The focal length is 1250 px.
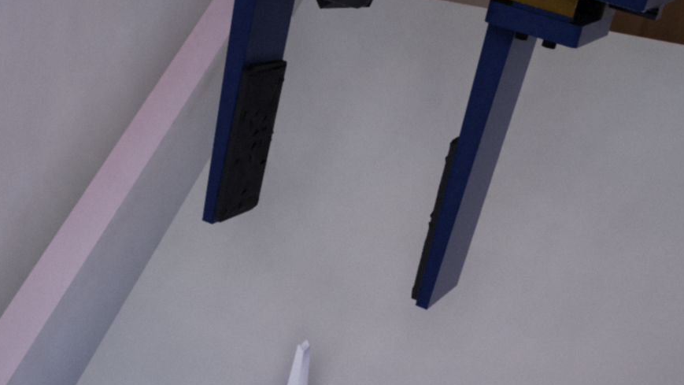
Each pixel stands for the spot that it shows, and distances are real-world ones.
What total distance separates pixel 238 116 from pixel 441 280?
8.0cm

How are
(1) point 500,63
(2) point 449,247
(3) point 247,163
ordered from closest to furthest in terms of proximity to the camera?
(1) point 500,63, (2) point 449,247, (3) point 247,163

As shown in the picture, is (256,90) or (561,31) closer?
(561,31)

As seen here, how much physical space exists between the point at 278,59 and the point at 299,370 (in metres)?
0.10

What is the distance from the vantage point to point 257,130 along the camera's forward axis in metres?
0.40

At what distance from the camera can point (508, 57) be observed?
343 millimetres

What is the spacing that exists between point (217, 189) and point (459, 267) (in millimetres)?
79

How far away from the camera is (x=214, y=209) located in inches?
15.42

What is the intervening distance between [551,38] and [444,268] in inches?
3.08

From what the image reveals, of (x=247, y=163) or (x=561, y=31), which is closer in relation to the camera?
(x=561, y=31)

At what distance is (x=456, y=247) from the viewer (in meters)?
0.37

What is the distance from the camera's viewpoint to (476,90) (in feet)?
1.14

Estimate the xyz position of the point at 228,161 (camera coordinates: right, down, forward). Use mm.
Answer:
(-35, -10, 386)

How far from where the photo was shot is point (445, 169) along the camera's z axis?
1.168 ft

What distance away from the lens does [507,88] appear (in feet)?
1.16

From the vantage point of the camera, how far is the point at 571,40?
0.33m

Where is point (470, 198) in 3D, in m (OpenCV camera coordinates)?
(0.037, 0.002, 0.364)

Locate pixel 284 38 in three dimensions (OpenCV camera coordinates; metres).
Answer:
(-0.018, -0.049, 0.396)

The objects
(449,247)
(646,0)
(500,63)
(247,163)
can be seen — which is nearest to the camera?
(646,0)

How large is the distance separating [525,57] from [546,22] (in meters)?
0.03

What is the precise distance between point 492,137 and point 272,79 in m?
0.08

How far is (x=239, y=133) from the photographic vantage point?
1.261 ft
